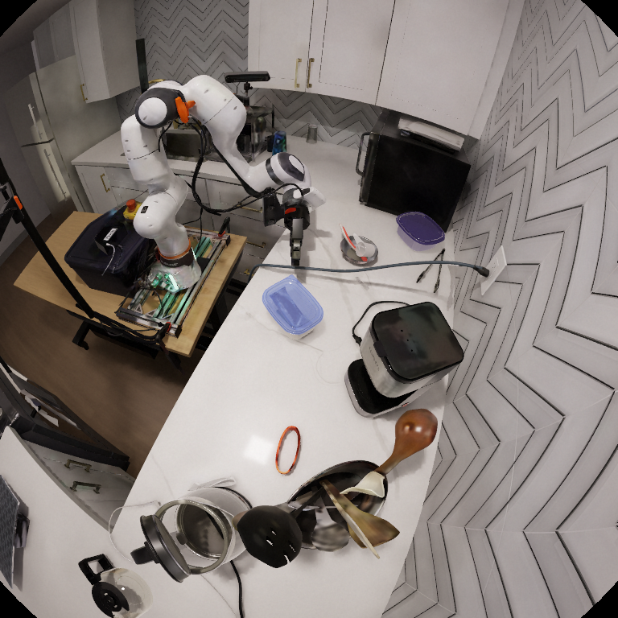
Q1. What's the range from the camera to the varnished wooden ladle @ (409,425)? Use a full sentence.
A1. By my estimate, the varnished wooden ladle @ (409,425) is 41 centimeters from the camera.

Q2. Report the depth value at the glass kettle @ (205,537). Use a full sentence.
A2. Along the camera's viewing axis, the glass kettle @ (205,537) is 39 centimeters out.

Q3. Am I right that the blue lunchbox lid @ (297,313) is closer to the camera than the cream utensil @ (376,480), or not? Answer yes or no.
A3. No

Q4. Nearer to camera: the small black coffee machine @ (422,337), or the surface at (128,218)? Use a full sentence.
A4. Looking at the small black coffee machine @ (422,337) and the surface at (128,218), the camera sits closer to the small black coffee machine @ (422,337).

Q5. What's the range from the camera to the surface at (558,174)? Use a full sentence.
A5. Relative to the camera, the surface at (558,174) sits at a depth of 36 centimeters.

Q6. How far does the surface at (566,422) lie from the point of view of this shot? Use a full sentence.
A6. From the viewpoint of this photo, the surface at (566,422) is 23 centimeters away.

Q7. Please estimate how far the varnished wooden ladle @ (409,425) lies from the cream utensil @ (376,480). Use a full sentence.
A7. The estimated distance from the cream utensil @ (376,480) to the varnished wooden ladle @ (409,425) is 12 centimeters.

